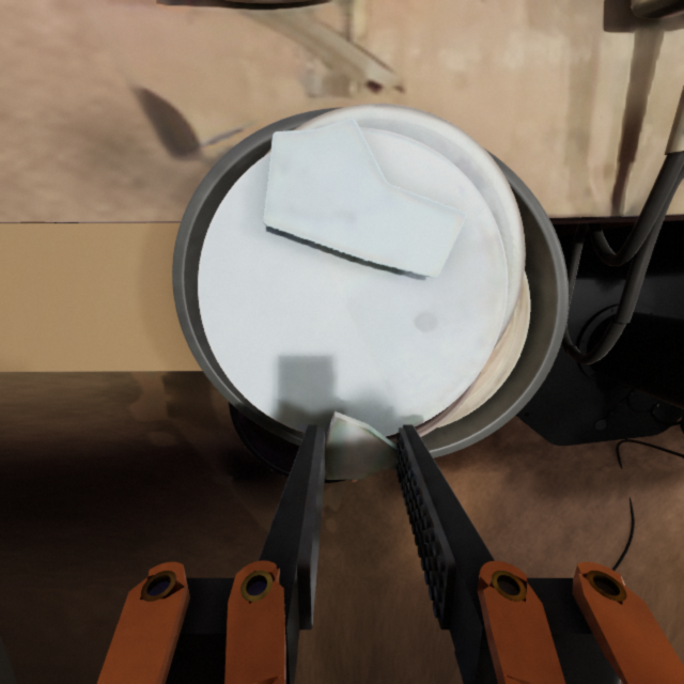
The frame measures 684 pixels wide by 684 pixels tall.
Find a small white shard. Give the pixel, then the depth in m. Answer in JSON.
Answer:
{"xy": [352, 452], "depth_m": 0.127}

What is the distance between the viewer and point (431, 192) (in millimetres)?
133

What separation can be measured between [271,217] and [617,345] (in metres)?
0.768

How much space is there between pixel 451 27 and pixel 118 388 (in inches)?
54.08

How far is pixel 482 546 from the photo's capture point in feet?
0.239

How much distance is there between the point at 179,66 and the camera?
0.554 feet

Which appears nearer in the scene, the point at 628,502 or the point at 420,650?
the point at 628,502

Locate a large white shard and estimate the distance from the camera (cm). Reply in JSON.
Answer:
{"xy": [345, 190], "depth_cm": 12.1}

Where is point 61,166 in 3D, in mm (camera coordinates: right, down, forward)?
(-166, -104, 180)

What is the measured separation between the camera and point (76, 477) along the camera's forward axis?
48.48 inches

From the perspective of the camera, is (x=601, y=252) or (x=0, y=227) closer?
(x=0, y=227)

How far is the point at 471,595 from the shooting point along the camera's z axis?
6.2cm

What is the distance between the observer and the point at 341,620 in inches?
55.88

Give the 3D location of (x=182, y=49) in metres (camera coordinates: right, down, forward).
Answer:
(-0.088, -0.160, 0.167)

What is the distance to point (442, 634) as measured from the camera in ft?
4.736

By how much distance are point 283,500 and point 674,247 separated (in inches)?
37.63

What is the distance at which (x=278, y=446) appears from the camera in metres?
1.013

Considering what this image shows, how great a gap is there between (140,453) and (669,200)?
152.4cm

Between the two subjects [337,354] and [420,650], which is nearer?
[337,354]
